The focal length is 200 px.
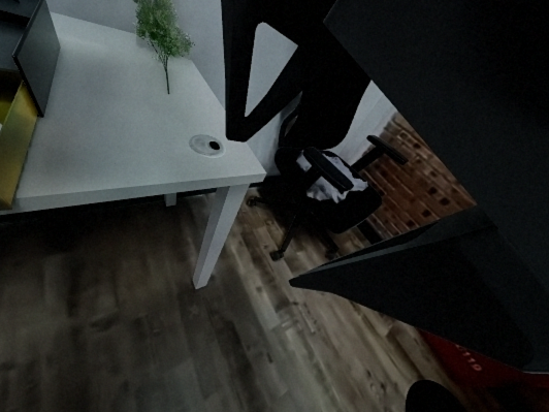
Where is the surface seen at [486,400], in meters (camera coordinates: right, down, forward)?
(1.159, 1.062, 1.126)

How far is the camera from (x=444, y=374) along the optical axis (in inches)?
44.32

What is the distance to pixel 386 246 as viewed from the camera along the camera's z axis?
0.081 metres

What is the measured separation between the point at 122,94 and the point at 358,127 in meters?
1.286

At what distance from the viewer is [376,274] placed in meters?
0.046

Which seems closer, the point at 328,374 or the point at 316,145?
the point at 328,374

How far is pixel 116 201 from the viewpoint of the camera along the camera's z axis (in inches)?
38.92

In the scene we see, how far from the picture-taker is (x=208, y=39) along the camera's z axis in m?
0.689

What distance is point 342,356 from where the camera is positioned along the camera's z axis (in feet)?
3.198

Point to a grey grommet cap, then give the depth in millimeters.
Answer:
(198,144), 383 millimeters

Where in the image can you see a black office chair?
(331, 117)

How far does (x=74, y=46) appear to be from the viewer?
431mm

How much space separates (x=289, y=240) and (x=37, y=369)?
3.393ft

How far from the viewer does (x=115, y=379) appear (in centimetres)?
65.0

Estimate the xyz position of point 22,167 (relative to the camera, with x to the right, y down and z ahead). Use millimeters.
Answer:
(-301, -45, 235)

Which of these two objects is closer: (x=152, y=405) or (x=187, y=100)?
(x=187, y=100)

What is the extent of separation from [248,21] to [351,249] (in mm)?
1549

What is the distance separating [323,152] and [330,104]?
295mm

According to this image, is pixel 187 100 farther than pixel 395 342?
No
